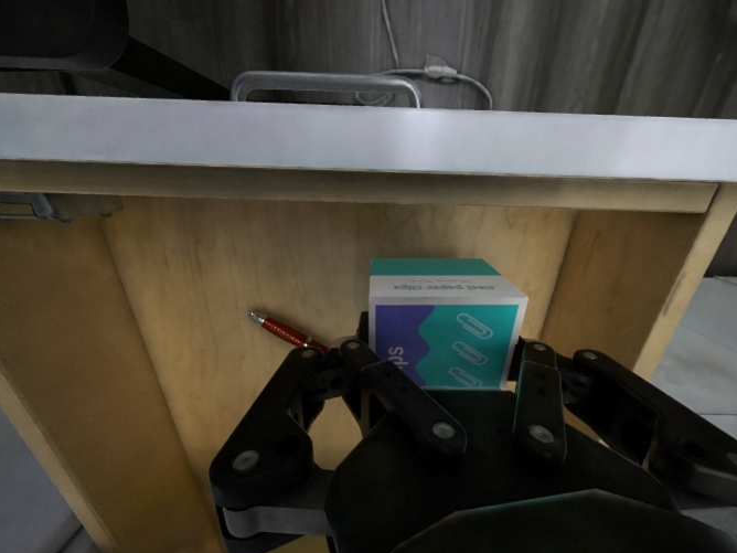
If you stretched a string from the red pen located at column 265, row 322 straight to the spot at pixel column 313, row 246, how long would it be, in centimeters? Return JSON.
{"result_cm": 7.6}

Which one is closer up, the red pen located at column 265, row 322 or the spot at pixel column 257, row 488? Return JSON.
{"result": "spot at pixel column 257, row 488"}

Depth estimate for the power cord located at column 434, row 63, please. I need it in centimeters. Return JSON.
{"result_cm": 72.3}

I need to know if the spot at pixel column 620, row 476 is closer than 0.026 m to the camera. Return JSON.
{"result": false}

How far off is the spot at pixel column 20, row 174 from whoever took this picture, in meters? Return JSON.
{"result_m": 0.122}

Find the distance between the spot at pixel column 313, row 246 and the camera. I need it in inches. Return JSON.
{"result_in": 8.3}

